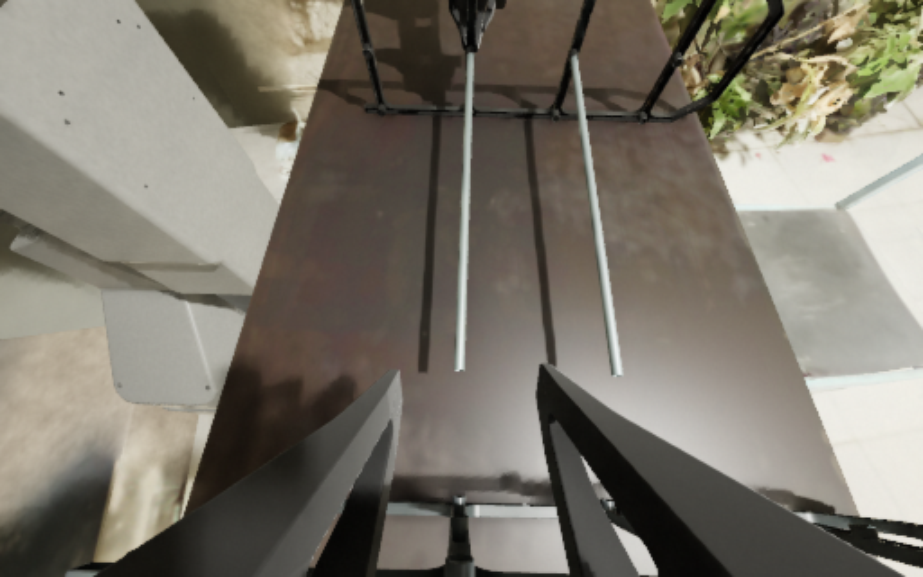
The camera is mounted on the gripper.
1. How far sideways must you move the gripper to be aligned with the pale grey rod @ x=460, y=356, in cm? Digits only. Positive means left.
0.3
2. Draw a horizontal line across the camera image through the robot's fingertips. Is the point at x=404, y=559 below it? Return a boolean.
true
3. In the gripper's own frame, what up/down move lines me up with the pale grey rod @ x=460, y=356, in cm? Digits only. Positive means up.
-9.3
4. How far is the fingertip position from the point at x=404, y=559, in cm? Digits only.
25.8
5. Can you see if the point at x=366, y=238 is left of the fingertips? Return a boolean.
true
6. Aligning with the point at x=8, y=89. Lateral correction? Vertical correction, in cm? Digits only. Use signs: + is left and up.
32.7, 9.6
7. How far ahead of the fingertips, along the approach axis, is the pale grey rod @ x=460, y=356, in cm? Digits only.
13.3
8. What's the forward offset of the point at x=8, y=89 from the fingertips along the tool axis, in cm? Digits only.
19.5
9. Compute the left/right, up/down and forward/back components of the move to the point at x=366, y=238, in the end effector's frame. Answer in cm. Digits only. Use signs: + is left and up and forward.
11.7, -5.1, 30.4
